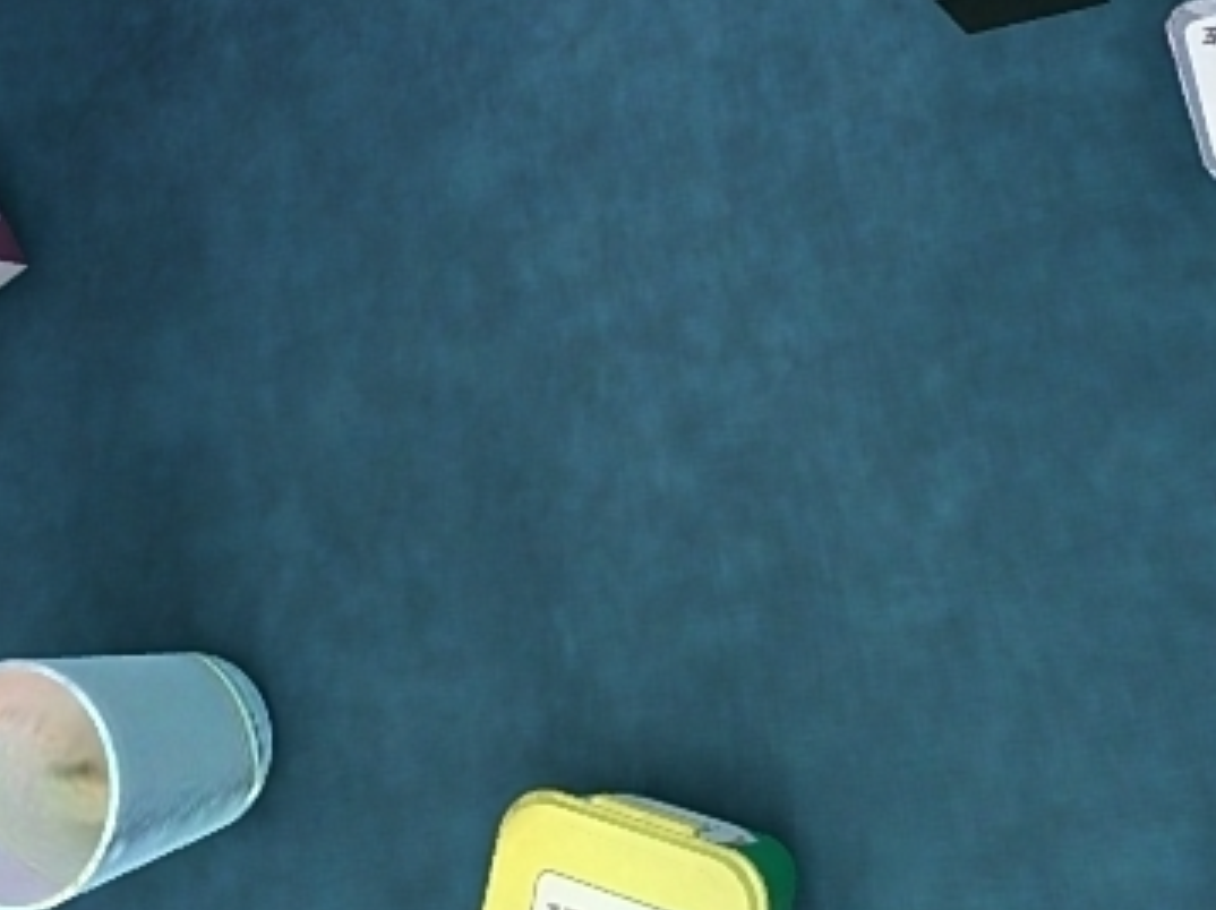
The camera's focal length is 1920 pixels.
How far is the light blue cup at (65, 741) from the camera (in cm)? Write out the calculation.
Physical size ≈ 7.3 cm
Opposite edges: (62, 659), (72, 895)
Size in pixels = sqrt((72 - 62)^2 + (895 - 659)^2) = 236 px
Distance = focal length * physical size / size in pixels = 1920 * 7.3 / 236 = 59.4 cm
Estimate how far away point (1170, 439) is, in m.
0.606
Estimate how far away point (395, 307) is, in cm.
69.9
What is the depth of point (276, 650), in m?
0.700
